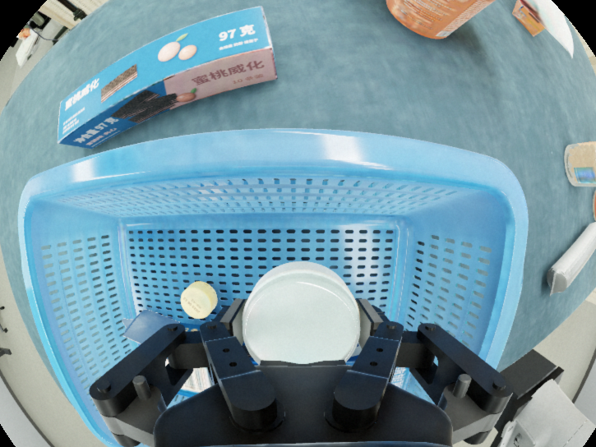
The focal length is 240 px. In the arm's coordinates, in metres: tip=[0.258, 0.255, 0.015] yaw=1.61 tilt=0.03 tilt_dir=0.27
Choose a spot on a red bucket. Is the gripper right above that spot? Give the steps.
Red bucket: pixel (441, 13)
Where the gripper would land: (299, 284)
Error right in the picture ≈ 0.128 m
Error up in the picture ≈ 0.258 m
Picture right, in the arm's axes = (cos(yaw), sin(yaw)) = (cos(1.61), sin(1.61)) = (-0.039, 0.999)
Picture up, in the arm's axes = (-sin(yaw), cos(yaw)) = (-0.999, -0.039)
Move = error right * picture right + error up * picture up = 0.128 * (-0.039, 0.999) + 0.258 * (-0.999, -0.039) = (-0.263, 0.118) m
New position = tip + move = (0.258, 0.255) + (-0.263, 0.118) = (-0.005, 0.373) m
Length of the move = sqrt((-0.263)^2 + 0.118^2) = 0.288 m
Lined up (within 0.02 m)? 0.288 >= 0.02, so no
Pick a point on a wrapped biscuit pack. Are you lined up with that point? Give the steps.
Wrapped biscuit pack: pixel (564, 269)
Where the gripper would land: (299, 284)
Error right in the picture ≈ 0.357 m
Error up in the picture ≈ 0.007 m
Picture right, in the arm's axes = (cos(yaw), sin(yaw)) = (cos(1.61), sin(1.61)) = (-0.039, 0.999)
Picture up, in the arm's axes = (-sin(yaw), cos(yaw)) = (-0.999, -0.039)
Move = error right * picture right + error up * picture up = 0.357 * (-0.039, 0.999) + 0.007 * (-0.999, -0.039) = (-0.021, 0.356) m
New position = tip + move = (0.258, 0.255) + (-0.021, 0.356) = (0.237, 0.611) m
Length of the move = sqrt((-0.021)^2 + 0.356^2) = 0.357 m
Lined up (within 0.02 m)? 0.357 >= 0.02, so no
